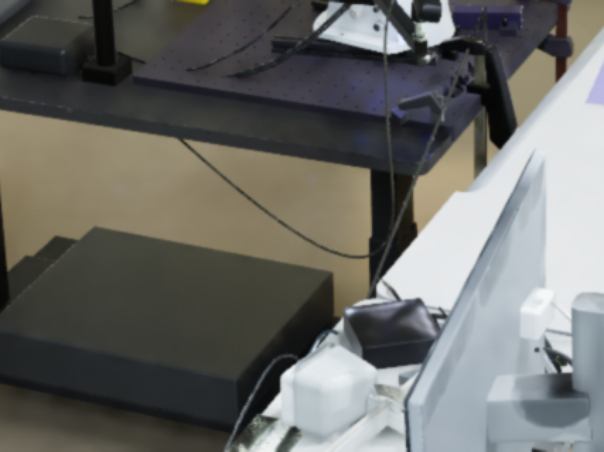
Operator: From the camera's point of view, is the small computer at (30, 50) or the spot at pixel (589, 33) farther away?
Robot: the spot at pixel (589, 33)
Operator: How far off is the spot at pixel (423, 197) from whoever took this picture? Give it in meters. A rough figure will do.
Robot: roughly 5.8 m
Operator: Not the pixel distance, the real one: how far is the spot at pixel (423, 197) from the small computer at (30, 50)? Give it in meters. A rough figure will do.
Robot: roughly 1.4 m
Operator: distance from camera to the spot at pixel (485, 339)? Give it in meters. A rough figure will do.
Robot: roughly 3.1 m
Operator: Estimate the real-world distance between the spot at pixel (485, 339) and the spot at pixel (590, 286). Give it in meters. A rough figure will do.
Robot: roughly 0.9 m
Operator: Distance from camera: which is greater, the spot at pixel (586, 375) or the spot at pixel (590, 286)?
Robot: the spot at pixel (590, 286)
